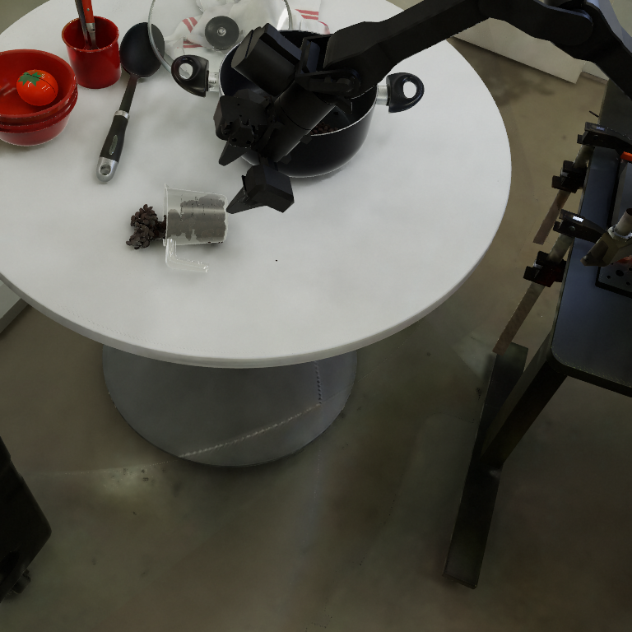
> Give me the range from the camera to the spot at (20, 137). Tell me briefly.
Looks like 115.3 cm.
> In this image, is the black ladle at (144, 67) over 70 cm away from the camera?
yes
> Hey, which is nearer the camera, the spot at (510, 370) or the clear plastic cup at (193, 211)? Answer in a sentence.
The clear plastic cup at (193, 211) is closer.
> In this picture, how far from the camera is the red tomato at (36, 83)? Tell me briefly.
About 116.9 cm from the camera.
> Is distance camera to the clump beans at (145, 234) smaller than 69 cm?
no
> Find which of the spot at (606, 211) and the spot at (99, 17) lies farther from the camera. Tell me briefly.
Farther: the spot at (99, 17)
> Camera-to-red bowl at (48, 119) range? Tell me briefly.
Close to 113.4 cm.
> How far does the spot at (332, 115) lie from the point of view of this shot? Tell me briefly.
Maybe 129.5 cm.
